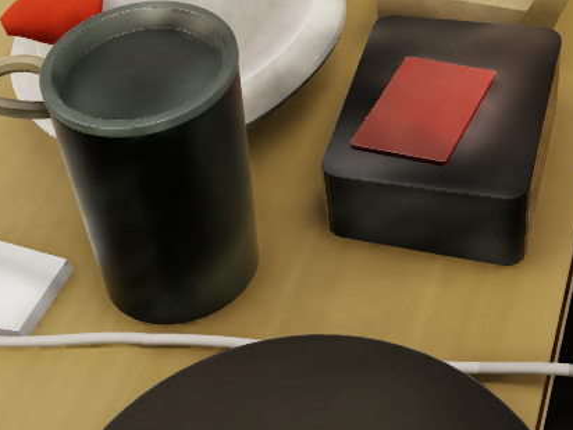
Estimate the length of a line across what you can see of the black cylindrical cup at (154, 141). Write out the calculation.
Real span ≈ 14.1 cm
Opposite edges: (73, 28), (253, 279)
Apparent span = √((253 - 73)² + (279 - 28)²) = 309 px
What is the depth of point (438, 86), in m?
0.557
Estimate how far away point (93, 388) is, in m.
0.512
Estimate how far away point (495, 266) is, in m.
0.539
